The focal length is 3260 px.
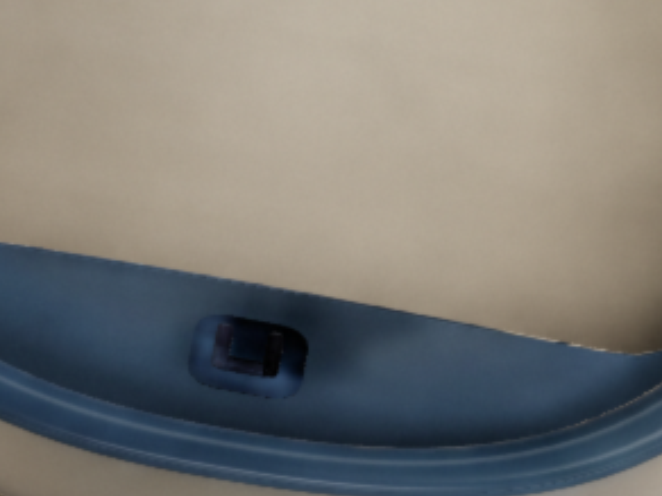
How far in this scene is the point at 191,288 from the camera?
1.169ft

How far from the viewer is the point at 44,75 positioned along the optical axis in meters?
0.394

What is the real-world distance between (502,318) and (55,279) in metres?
0.059

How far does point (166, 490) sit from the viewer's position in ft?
1.139

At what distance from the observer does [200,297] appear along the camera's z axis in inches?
14.02

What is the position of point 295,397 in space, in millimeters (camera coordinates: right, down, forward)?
(-4, 16, 353)

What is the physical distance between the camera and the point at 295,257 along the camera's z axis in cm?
38.8

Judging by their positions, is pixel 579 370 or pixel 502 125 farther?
pixel 502 125

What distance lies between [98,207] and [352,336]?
4.8 cm

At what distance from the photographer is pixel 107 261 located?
35.7 centimetres

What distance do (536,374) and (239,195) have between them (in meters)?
0.053

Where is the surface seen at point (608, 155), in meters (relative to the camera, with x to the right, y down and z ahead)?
(0.033, -0.011, 0.392)

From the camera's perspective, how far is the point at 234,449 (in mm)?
338

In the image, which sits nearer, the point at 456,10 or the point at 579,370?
the point at 579,370

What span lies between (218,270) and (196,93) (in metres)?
0.022

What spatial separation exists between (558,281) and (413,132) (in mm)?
25

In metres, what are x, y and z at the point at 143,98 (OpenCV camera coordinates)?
(-0.022, -0.018, 0.394)

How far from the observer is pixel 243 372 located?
0.353 m

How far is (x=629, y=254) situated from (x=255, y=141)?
4.7 centimetres

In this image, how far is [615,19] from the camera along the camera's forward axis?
397 mm
